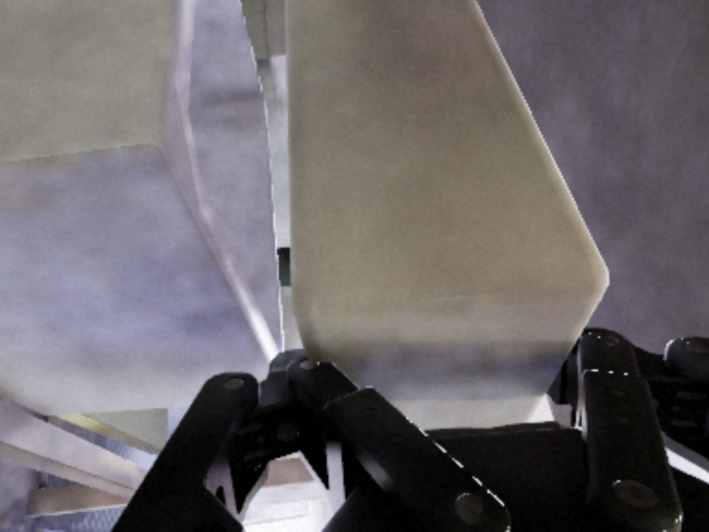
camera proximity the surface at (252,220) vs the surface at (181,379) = surface at (181,379)
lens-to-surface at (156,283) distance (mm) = 271
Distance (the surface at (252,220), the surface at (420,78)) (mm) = 396
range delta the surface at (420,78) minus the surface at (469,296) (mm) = 41
